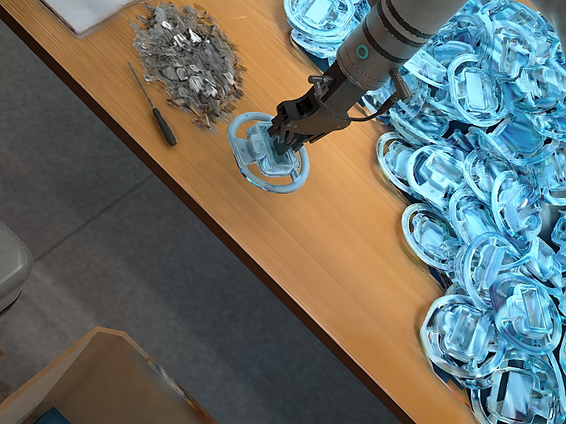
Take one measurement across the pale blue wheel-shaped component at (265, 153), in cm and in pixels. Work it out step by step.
Physical size ≈ 10.6 cm
Opposite edges: (232, 120), (300, 187)
Size in the image = sqrt((300 - 232)^2 + (187 - 120)^2) = 95 px
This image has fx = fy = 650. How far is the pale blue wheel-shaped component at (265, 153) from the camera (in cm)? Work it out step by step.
Depth = focal length * physical size / size in the image = 650 * 10.6 / 95 = 72.5 cm
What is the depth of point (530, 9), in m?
0.97
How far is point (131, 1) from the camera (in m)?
0.81
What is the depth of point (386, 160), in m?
0.90
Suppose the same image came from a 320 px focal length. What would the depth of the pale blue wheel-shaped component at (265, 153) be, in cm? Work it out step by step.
Depth = focal length * physical size / size in the image = 320 * 10.6 / 95 = 35.7 cm
